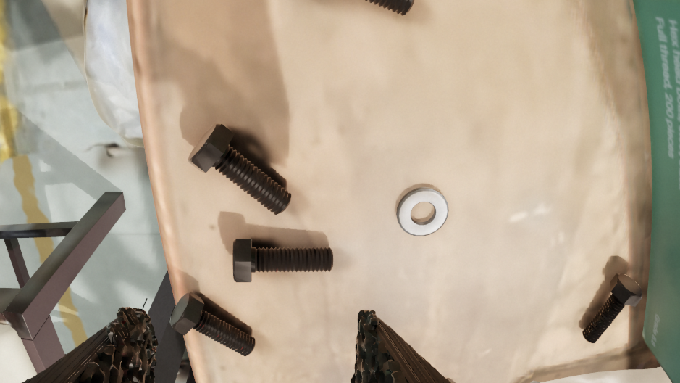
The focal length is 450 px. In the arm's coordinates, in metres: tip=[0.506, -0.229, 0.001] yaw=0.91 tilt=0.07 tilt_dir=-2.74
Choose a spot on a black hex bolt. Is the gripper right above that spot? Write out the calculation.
Black hex bolt: at (277, 258)
Where the gripper would land: (268, 232)
Offset right in the picture ≈ 0.003 m
Offset up in the picture ≈ -0.004 m
Picture right, in the arm's axes = (cos(yaw), sin(yaw)) = (cos(0.91), sin(0.91)) = (0.614, 0.790)
Picture up, in the arm's axes = (-sin(yaw), cos(yaw)) = (-0.790, 0.614)
Move = offset right · picture right + offset up · picture up = 0.003 · (0.614, 0.790) + (-0.004) · (-0.790, 0.614) = (0.005, 0.000) m
New position = tip + move = (0.506, -0.229) + (0.005, 0.000) = (0.511, -0.229) m
Distance to move = √(0.005² + 0.000²) = 0.005 m
Lined up (within 0.02 m)? 0.005 < 0.02, so yes
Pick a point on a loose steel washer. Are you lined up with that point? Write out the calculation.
Loose steel washer: at (416, 229)
Where the gripper would land: (268, 232)
Offset right in the picture ≈ 0.046 m
Offset up in the picture ≈ 0.005 m
Picture right, in the arm's axes = (cos(yaw), sin(yaw)) = (cos(0.91), sin(0.91)) = (0.614, 0.790)
Picture up, in the arm's axes = (-sin(yaw), cos(yaw)) = (-0.790, 0.614)
Move = offset right · picture right + offset up · picture up = 0.046 · (0.614, 0.790) + 0.005 · (-0.790, 0.614) = (0.024, 0.039) m
New position = tip + move = (0.506, -0.229) + (0.024, 0.039) = (0.530, -0.190) m
Distance to move = √(0.024² + 0.039²) = 0.046 m
Lined up (within 0.02 m)? 0.046 ≥ 0.02, so no
